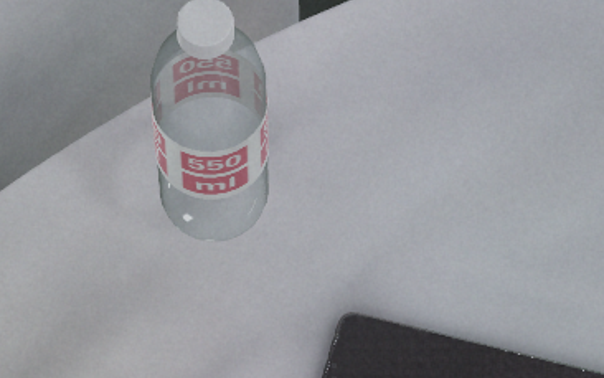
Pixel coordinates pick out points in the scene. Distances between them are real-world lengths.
Going straight from the point at <566, 296> to the point at <4, 345> covers 1 foot.
The point at <589, 66> is at a depth of 7 feet.
The image puts the point at <314, 233> at a depth of 7 feet.
The camera is separated from the point at <350, 365> by 7 feet.
Seen from the camera, the point at <566, 296> lies at a depth of 7 feet.
